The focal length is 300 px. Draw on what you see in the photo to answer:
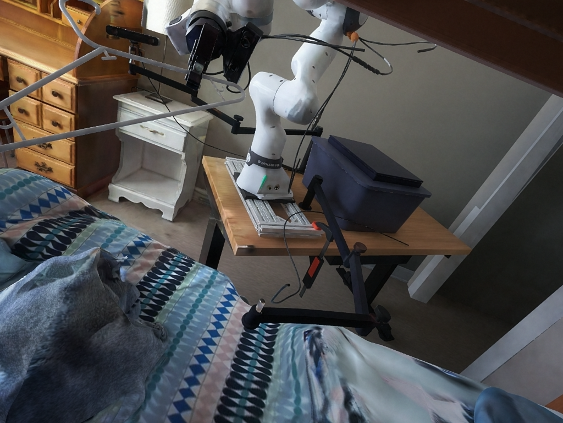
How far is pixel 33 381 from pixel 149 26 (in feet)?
5.372

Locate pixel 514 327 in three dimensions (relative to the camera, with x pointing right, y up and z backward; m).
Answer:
(1.075, -0.533, -1.370)

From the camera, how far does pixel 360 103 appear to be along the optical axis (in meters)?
1.859

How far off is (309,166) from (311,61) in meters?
0.505

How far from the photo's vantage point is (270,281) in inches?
74.25

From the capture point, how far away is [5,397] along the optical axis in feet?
1.503

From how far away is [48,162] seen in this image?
1.702 m

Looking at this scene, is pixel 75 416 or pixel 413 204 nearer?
pixel 75 416

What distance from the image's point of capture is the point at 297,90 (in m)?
0.900

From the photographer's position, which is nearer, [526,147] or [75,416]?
[75,416]

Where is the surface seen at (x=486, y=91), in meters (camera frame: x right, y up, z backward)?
(1.193, 0.700, -1.733)

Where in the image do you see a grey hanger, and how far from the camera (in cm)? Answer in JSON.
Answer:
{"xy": [27, 90], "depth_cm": 37.6}

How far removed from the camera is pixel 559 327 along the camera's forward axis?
1202 millimetres

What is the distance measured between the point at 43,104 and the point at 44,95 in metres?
0.055

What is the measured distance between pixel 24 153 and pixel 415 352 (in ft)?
8.455

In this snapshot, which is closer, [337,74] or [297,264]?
[337,74]

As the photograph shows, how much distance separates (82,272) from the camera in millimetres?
541

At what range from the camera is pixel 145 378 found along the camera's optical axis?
0.607 meters
